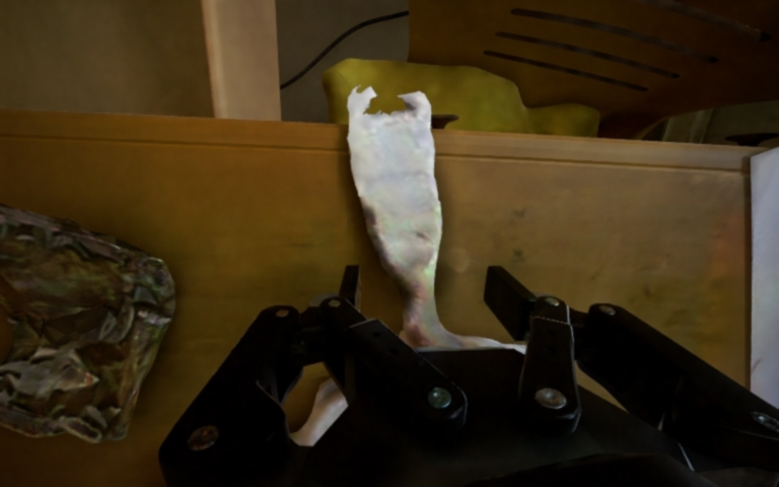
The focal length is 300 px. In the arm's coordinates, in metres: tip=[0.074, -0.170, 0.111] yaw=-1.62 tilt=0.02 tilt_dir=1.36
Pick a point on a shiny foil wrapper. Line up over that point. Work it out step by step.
Shiny foil wrapper: pixel (126, 298)
Where the gripper would land: (418, 267)
Error right in the picture ≈ -0.168 m
Error up in the picture ≈ -0.016 m
Picture right, in the arm's axes = (cos(yaw), sin(yaw)) = (cos(-1.62), sin(-1.62)) = (-0.049, -0.999)
Picture up, in the arm's axes = (-sin(yaw), cos(yaw)) = (0.999, -0.049)
Move = error right × picture right + error up × picture up = -0.168 × (-0.049, -0.999) + (-0.016) × (0.999, -0.049) = (-0.008, 0.169) m
Target = tip + move = (0.074, -0.170) + (-0.008, 0.169) = (0.066, -0.001) m
Length of the move = √((-0.008)² + 0.169²) = 0.169 m
Lined up already (within 0.02 m)? 0.169 ≥ 0.02, so no
